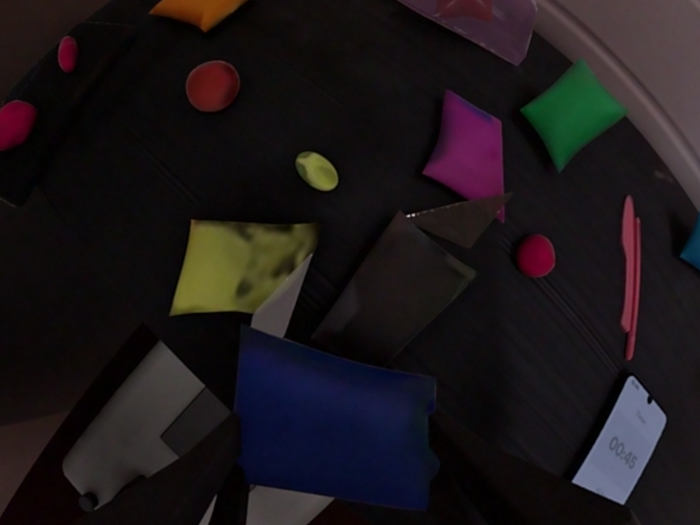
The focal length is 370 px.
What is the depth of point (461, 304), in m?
0.196
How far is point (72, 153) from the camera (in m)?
0.192
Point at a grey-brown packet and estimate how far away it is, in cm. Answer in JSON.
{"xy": [372, 319], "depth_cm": 17.1}
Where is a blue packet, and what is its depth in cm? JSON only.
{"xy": [288, 446], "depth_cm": 9.6}
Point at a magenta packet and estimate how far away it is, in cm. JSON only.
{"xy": [467, 164], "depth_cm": 18.3}
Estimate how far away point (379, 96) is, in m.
0.210
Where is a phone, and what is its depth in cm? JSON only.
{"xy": [607, 446], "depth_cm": 18.3}
